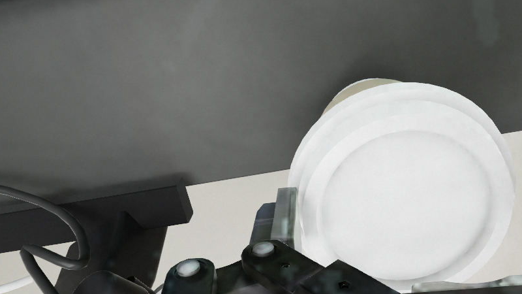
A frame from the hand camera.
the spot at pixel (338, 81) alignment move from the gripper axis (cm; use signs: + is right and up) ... [-2, 2]
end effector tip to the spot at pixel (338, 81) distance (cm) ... 9
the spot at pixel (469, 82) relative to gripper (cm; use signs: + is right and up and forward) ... [5, 2, 9]
